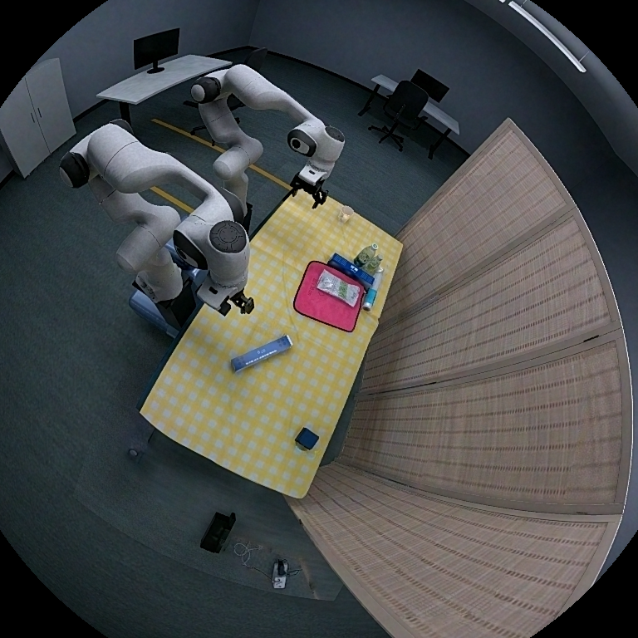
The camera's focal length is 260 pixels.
3D dist the folding screen at (517, 354) to the dark blue long box at (337, 259) ... 884 millimetres
distance from camera to the black case at (218, 526) ... 1185 millimetres
camera-to-folding screen at (517, 354) distance ... 724 millimetres
the blue cookie box at (279, 345) range from camera ... 1009 millimetres
the pinkish-red cloth at (306, 301) distance from viewpoint ... 1157 millimetres
the dark blue long box at (337, 259) z distance from camera ... 1239 millimetres
the spot at pixel (420, 411)-the spot at pixel (449, 453) closer to camera ... the spot at pixel (449, 453)
